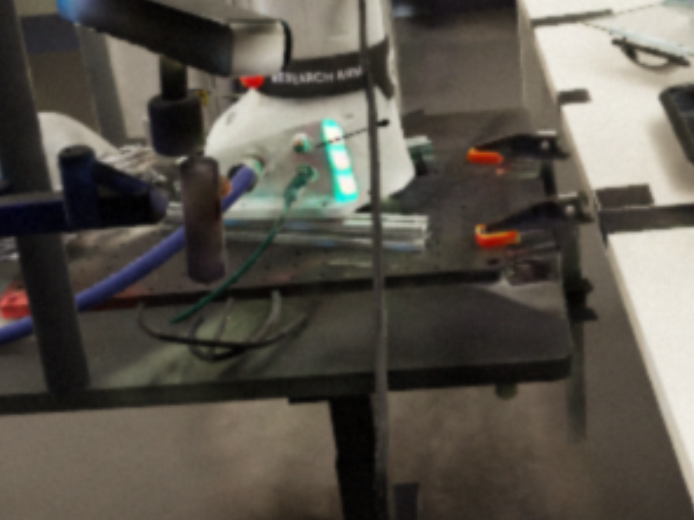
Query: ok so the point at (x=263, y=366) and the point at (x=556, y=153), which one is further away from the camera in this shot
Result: The point at (x=556, y=153)
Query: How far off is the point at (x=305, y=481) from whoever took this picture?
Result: 201.8 cm
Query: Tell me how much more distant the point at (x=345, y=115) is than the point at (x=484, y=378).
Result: 17.1 cm
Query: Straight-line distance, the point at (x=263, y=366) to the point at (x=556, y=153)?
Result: 43.4 cm
